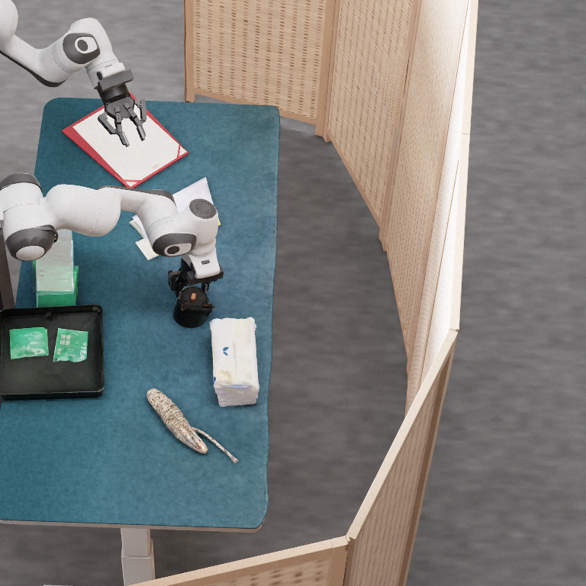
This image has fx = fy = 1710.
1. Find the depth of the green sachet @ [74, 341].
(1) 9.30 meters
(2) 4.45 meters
2
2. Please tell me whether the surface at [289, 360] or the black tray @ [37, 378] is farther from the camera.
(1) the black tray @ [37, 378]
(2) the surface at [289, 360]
2
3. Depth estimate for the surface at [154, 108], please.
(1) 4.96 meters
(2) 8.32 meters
1
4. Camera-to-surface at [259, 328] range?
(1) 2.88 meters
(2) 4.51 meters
2
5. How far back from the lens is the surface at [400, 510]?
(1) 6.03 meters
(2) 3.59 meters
2
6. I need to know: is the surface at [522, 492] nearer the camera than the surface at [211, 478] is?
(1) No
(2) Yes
1
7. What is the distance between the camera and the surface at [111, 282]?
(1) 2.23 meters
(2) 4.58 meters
2
